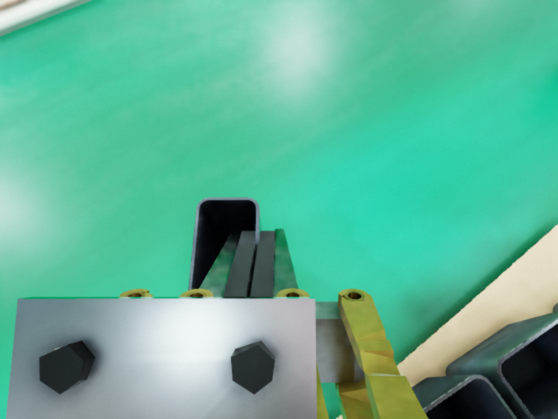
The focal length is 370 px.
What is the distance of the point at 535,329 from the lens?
16.5 cm

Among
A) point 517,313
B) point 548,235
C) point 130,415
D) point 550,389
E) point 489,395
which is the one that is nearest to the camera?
point 130,415

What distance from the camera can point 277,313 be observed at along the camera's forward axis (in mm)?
34

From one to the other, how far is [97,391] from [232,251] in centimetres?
12.5

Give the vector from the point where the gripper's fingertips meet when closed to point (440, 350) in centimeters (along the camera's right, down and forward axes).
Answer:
(9.9, 5.7, 1.8)

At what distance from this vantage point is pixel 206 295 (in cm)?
11.1

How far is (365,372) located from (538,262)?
0.656 feet

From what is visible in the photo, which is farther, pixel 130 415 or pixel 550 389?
pixel 550 389

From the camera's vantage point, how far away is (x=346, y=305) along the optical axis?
0.106 m

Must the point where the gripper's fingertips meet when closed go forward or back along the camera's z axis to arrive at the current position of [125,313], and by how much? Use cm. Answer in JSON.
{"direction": "back", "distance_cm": 15.3}

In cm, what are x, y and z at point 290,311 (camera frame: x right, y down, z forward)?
(0.1, 0.9, 3.4)

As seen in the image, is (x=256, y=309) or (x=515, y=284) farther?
(x=515, y=284)

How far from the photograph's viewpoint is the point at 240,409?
0.106 feet

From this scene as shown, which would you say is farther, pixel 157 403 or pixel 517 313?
pixel 517 313

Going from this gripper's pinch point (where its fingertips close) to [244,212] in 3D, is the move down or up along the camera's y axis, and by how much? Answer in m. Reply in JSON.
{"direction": "up", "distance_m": 0.019}

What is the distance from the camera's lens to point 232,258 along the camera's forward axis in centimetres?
15.0

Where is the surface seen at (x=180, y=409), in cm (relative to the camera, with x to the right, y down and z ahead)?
(-0.9, 1.7, 3.2)

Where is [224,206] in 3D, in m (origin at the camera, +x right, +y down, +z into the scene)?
(-0.027, -0.002, 0.186)

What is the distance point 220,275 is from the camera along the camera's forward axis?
0.444 feet

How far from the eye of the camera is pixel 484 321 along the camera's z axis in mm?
211

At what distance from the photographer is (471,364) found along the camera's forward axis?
174 millimetres

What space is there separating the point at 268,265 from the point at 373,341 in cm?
6.3

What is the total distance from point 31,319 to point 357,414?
95 mm

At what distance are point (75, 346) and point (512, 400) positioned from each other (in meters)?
0.174

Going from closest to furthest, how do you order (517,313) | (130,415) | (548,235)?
(130,415)
(517,313)
(548,235)

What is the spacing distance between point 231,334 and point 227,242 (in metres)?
0.135

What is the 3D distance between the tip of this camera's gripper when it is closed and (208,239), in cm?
3.1
